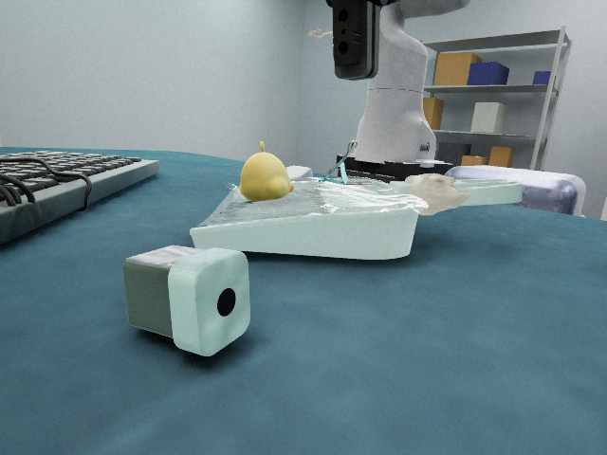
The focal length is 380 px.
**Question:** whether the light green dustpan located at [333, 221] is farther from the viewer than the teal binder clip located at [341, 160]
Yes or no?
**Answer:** No.

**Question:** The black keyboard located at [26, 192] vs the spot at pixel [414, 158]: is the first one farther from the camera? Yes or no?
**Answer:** No.

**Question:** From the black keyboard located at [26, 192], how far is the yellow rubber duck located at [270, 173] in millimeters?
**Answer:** Approximately 131 mm.

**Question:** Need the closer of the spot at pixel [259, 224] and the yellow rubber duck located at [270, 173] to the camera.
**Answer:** The spot at pixel [259, 224].

